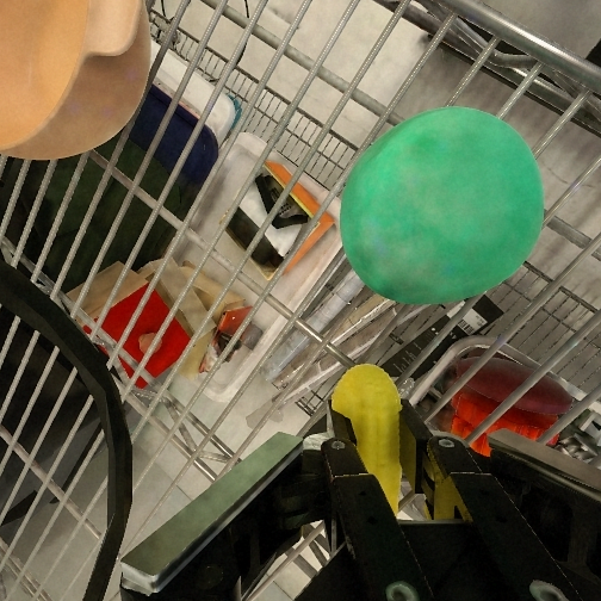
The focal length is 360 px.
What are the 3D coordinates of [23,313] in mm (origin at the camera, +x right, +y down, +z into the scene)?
(-47, 2, 61)

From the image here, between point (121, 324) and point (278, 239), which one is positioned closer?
point (121, 324)

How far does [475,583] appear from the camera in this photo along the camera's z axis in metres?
0.071

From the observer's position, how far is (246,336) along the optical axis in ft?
2.172

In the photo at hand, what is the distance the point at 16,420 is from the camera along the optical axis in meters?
0.609

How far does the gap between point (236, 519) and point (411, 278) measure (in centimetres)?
8.2

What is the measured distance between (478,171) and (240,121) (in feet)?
0.413

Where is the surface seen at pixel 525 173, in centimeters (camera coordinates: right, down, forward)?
(6.3, -3.6, 10.1)

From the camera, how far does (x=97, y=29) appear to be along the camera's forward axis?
0.135m

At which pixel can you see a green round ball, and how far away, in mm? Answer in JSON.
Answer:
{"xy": [477, 209], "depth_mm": 98}

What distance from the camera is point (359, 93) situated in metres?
0.163

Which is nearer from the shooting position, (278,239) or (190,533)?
(190,533)

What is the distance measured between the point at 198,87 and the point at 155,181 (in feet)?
0.626

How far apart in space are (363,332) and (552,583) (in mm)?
662

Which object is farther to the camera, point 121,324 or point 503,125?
point 121,324

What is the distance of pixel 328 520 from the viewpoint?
115 millimetres

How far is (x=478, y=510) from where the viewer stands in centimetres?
8.2

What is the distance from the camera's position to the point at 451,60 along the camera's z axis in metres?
0.758
